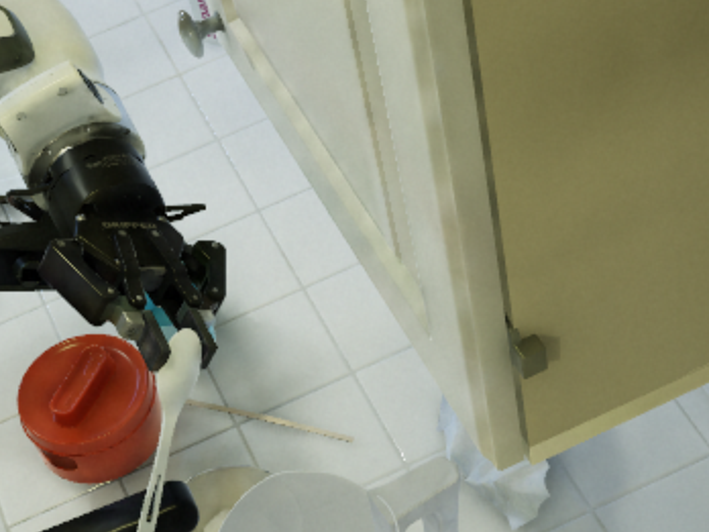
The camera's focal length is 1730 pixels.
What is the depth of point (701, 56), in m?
0.693
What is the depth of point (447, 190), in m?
0.702
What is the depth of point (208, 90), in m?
1.777
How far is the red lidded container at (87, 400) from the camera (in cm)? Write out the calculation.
True size ≈ 13.2 cm
Edge pixels: (53, 346), (132, 470)
Size in pixels = √((132 - 53)² + (470 - 346)²) = 147 px
Distance = focal length × true size / size in pixels = 1730 × 13.2 / 147 = 155.3 cm
